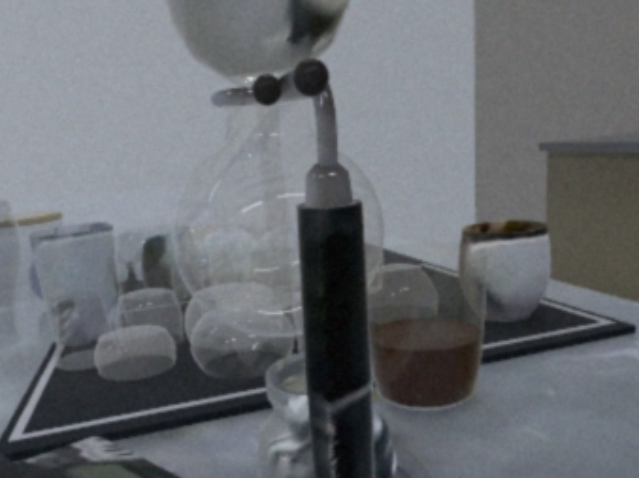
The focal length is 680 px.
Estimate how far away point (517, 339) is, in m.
0.501
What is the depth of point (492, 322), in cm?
54.7
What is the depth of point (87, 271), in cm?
57.3
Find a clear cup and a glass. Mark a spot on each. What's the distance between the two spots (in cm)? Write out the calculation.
Clear cup: pixel (81, 337), depth ≈ 52.5 cm
Glass: pixel (123, 360), depth ≈ 48.7 cm
Offset across the image ≈ 4.3 cm
Depth offset = 52.5 - 48.7 = 3.8 cm
Total distance = sqrt(offset across the image^2 + depth offset^2) = sqrt(4.3^2 + 3.8^2) = 5.7 cm
